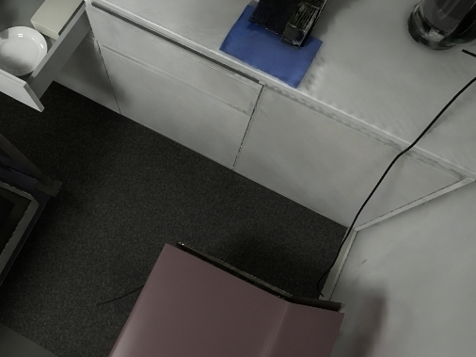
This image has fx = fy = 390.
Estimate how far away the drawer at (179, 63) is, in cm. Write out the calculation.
True size ≈ 59.7 cm
Edges: (89, 21), (257, 100)
Size in the image = √((257 − 89)² + (100 − 21)²) = 186 px
Distance from the camera = focal length × true size ÷ size in the image = 390 × 59.7 ÷ 186 = 125.2 cm
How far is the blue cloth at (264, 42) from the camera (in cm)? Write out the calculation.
True size ≈ 24.1 cm
Edges: (232, 26), (309, 65)
Size in the image = √((309 − 232)² + (65 − 26)²) = 86 px
Distance from the camera = focal length × true size ÷ size in the image = 390 × 24.1 ÷ 86 = 109.3 cm
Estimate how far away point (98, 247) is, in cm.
181.6
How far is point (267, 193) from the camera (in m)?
1.914
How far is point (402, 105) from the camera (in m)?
1.054
